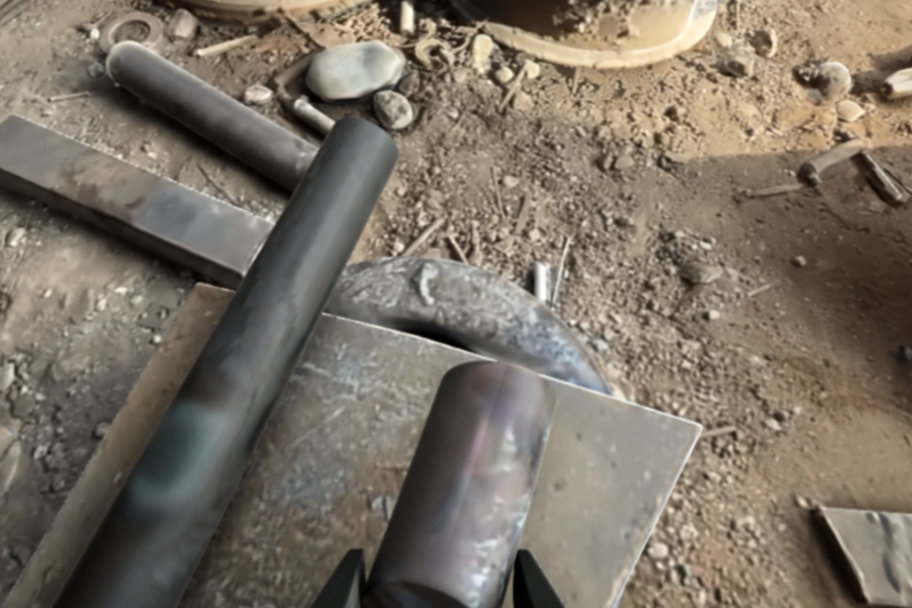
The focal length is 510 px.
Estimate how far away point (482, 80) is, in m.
0.395
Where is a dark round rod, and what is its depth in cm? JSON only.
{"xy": [201, 106], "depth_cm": 35.0}
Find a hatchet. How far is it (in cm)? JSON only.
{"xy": [878, 548], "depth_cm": 24.3}
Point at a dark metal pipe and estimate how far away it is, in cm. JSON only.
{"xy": [311, 246], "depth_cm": 16.2}
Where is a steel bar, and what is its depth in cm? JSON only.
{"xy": [212, 240], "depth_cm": 30.1}
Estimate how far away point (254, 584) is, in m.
0.144
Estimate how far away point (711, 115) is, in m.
0.391
